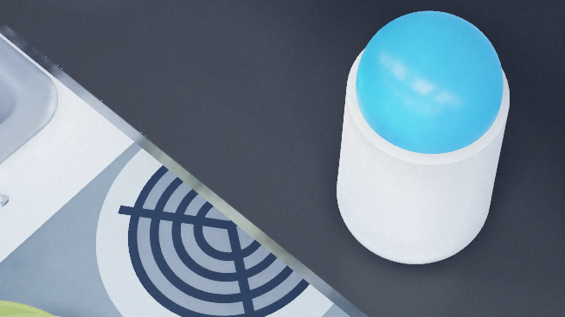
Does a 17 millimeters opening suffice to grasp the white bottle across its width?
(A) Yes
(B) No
B
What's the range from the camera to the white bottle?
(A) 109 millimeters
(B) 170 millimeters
B
